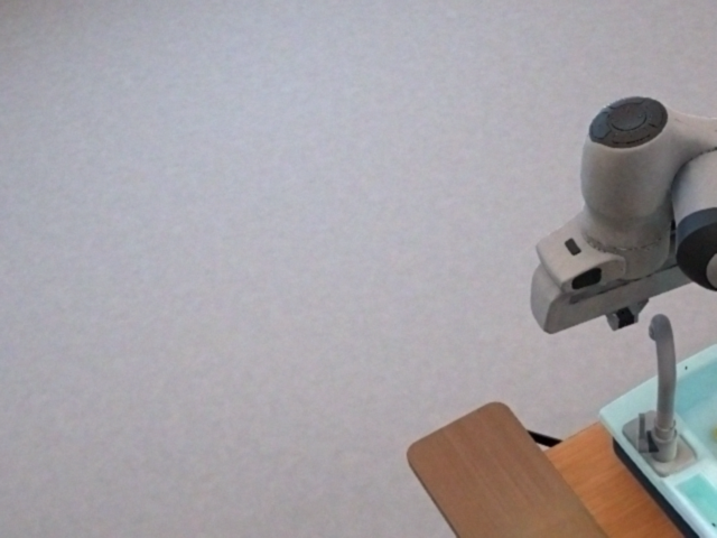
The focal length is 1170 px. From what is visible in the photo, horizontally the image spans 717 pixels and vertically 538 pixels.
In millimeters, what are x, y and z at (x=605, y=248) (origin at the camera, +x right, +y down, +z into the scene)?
(243, -20, 1151)

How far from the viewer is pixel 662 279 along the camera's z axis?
1.231m

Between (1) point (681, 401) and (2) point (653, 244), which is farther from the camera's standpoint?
(1) point (681, 401)

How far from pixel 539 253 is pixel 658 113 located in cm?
19.9

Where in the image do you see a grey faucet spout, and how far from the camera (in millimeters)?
(667, 367), 1224 millimeters

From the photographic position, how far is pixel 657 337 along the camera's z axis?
1236mm

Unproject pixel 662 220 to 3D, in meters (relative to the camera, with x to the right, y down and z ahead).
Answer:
(0.295, -0.047, 1.135)

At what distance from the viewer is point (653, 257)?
1157 millimetres

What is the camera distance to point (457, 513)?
1.323m

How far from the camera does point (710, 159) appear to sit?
107.0 cm

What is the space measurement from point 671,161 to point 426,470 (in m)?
0.487

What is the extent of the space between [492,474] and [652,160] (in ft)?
1.493

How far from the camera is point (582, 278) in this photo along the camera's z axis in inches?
45.69

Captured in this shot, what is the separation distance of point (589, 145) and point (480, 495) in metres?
0.454

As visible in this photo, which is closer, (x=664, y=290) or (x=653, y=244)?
(x=653, y=244)

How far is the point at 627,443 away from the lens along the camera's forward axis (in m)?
1.364

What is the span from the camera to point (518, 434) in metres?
1.381
